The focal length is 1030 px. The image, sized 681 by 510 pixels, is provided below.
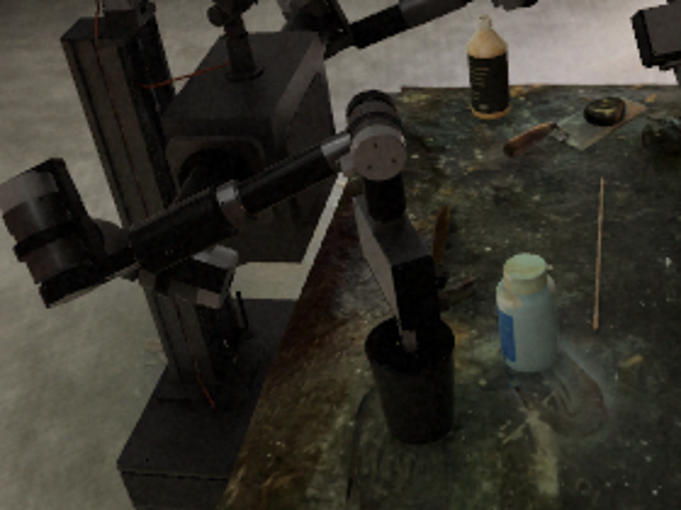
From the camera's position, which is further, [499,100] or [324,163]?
[499,100]

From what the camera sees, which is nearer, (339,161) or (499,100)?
(339,161)

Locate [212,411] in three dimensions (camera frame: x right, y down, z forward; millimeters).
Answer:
(-255, 313, 2075)

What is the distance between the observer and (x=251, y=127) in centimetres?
156.9

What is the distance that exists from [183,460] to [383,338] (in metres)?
0.89

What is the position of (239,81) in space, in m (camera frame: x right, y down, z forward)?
(-0.163, -0.282, 1.660)

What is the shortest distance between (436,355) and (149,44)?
83.5 cm

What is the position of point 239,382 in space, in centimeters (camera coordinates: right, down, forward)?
(-20.5, 25.9, 210.9)

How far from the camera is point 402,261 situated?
3.375 feet

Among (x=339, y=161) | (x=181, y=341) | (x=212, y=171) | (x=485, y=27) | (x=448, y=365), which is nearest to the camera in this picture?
(x=339, y=161)

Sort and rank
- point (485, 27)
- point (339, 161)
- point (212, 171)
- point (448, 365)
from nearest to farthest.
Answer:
1. point (339, 161)
2. point (448, 365)
3. point (212, 171)
4. point (485, 27)

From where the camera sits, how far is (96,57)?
1.69m

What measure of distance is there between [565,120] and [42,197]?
1009 millimetres

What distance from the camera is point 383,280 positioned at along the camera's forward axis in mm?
1095

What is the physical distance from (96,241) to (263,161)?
54.4cm

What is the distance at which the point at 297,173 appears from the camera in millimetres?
980

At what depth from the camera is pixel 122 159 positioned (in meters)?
1.81

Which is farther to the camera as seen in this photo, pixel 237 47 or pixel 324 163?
pixel 237 47

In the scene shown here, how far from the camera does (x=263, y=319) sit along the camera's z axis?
2.28 meters

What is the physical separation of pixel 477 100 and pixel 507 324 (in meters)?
0.65

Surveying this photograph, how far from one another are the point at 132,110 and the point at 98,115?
9.2 centimetres

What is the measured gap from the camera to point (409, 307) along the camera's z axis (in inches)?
41.44

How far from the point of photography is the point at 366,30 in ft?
6.57
